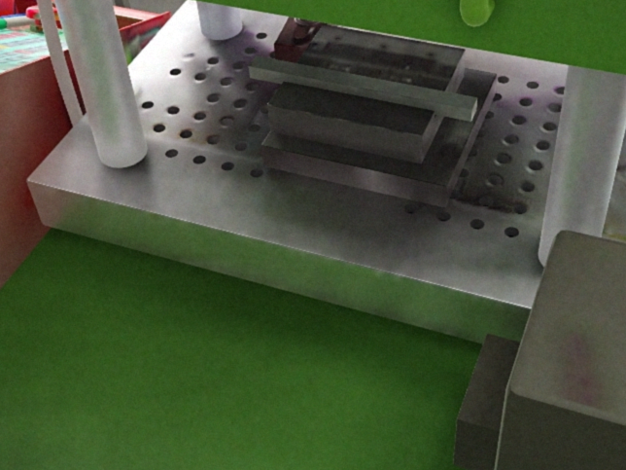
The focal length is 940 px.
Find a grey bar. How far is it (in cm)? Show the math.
Position in the image: (390, 91)
Edge pixels: (248, 65), (476, 110)
Size in pixels = sqrt((476 - 248)^2 + (110 - 65)^2) = 232 px
True size: about 18.3 cm
Distance = focal length * true size / size in pixels = 940 * 18.3 / 232 = 74.1 cm
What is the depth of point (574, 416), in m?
0.459
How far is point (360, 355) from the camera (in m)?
0.665
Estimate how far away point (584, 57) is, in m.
0.490
